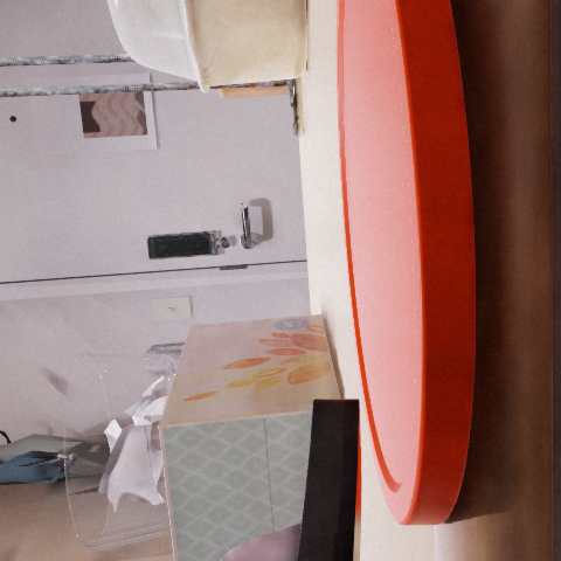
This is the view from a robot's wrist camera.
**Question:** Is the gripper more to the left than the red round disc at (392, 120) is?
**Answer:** Nope.

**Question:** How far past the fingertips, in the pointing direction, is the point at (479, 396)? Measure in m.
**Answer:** 0.029 m more.

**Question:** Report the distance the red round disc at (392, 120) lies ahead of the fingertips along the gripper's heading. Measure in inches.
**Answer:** Roughly 2.1 in.

